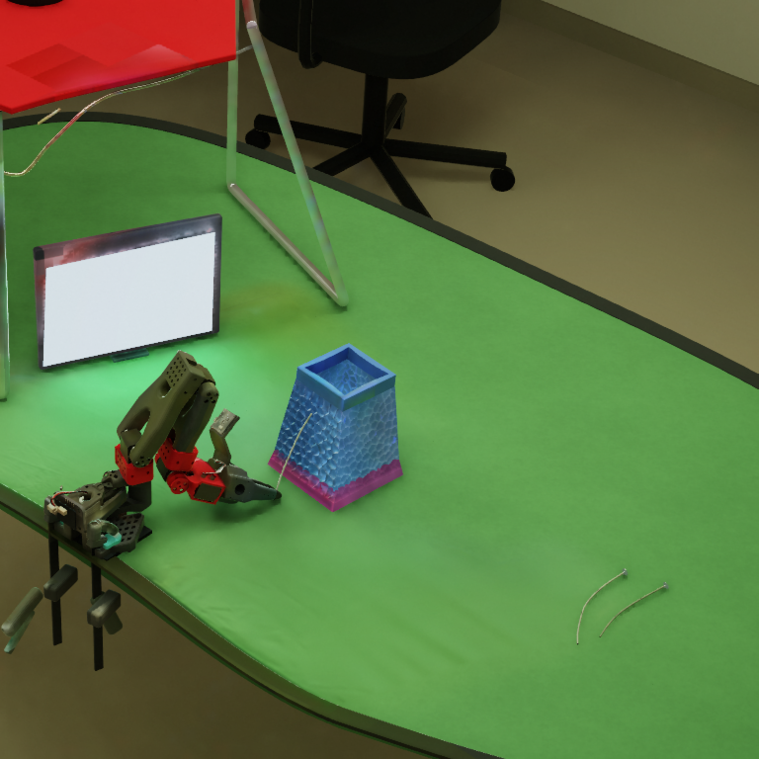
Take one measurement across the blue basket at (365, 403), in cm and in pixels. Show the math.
True size ≈ 20.2 cm
Endpoints: (323, 505), (370, 356)
Size in the image = √((370 - 323)² + (505 - 356)²) = 156 px
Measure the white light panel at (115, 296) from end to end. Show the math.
True size ≈ 26.8 cm
Endpoints: (35, 311), (220, 278)
Size in the image = √((220 - 35)² + (311 - 278)²) = 188 px
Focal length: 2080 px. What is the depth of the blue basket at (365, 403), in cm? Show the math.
Depth = focal length × true size / size in the image = 2080 × 20.2 / 156 = 269.3 cm
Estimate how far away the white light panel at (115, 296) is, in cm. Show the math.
Depth = focal length × true size / size in the image = 2080 × 26.8 / 188 = 296.5 cm
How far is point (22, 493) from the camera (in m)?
2.662
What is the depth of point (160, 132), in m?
3.475
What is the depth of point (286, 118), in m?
2.897
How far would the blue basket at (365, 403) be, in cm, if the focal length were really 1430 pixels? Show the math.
Depth = focal length × true size / size in the image = 1430 × 20.2 / 156 = 185.2 cm
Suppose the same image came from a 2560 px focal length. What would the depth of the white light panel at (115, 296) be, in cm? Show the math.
Depth = focal length × true size / size in the image = 2560 × 26.8 / 188 = 364.9 cm
